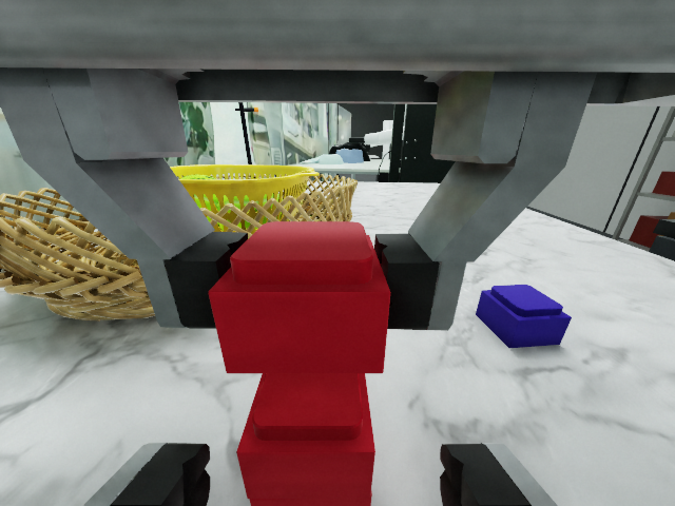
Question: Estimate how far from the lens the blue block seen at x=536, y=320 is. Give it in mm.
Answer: 135

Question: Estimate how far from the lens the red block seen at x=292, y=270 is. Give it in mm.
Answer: 44

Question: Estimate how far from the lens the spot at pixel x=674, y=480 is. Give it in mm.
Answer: 85

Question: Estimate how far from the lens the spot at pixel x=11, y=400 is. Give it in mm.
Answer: 110

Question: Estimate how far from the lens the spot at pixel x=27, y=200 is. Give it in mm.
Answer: 193

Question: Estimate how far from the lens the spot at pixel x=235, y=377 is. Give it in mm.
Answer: 122

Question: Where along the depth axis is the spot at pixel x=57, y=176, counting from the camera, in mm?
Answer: 39

